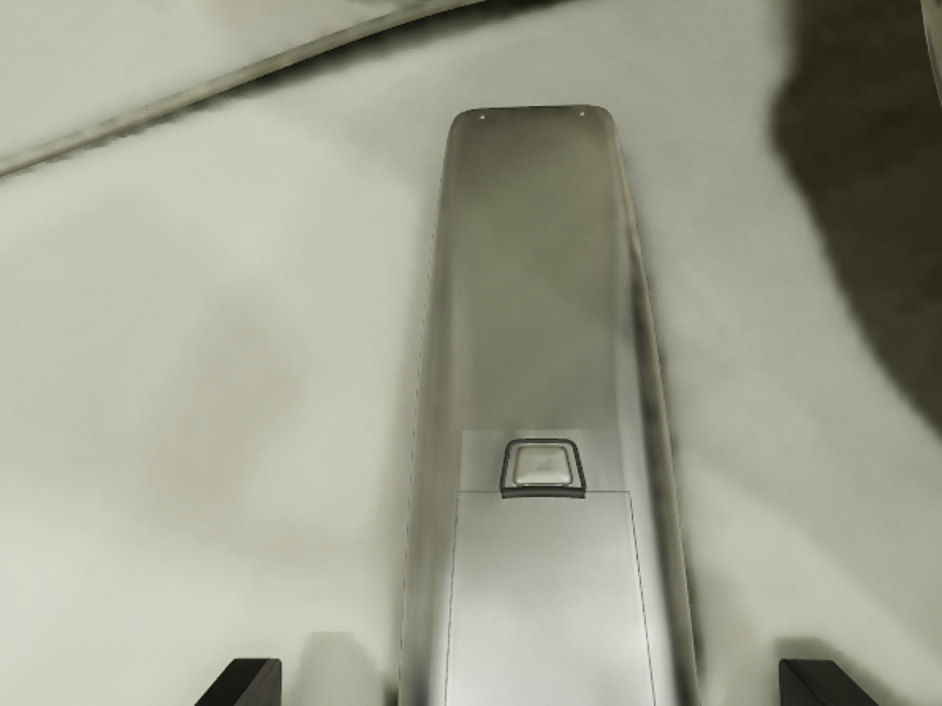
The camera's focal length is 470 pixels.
The distance separating the point at (178, 518) from the fingertips is 0.070m.
